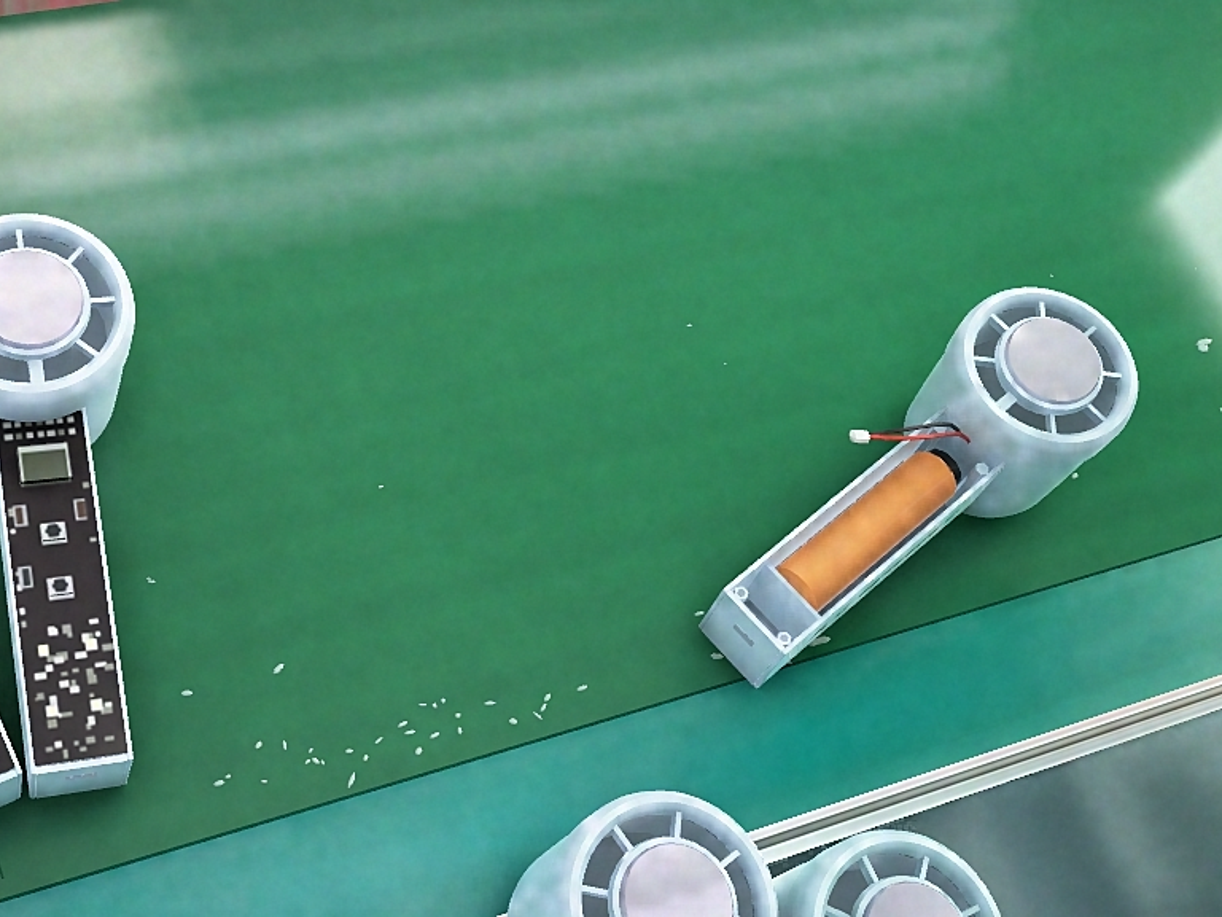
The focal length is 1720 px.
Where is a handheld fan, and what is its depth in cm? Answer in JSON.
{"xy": [1011, 446], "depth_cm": 52.1}
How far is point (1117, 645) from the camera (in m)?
0.557
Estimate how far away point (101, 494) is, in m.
0.513
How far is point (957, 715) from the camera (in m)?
0.533
